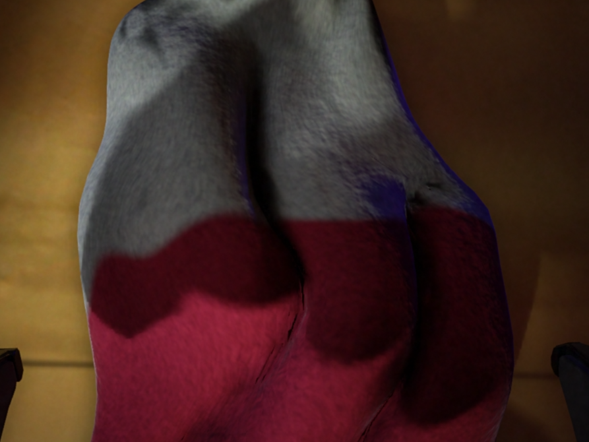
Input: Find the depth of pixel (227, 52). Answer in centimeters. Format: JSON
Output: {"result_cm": 12}
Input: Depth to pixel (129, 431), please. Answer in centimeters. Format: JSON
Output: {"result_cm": 12}
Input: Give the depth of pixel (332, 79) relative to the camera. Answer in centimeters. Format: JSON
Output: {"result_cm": 12}
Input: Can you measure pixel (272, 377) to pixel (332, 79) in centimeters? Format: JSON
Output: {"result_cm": 5}
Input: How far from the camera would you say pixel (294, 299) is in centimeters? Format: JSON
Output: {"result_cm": 11}
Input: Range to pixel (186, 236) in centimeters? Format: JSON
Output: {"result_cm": 11}
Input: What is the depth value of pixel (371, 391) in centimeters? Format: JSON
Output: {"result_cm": 11}
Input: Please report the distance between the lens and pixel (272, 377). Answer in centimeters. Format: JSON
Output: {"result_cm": 11}
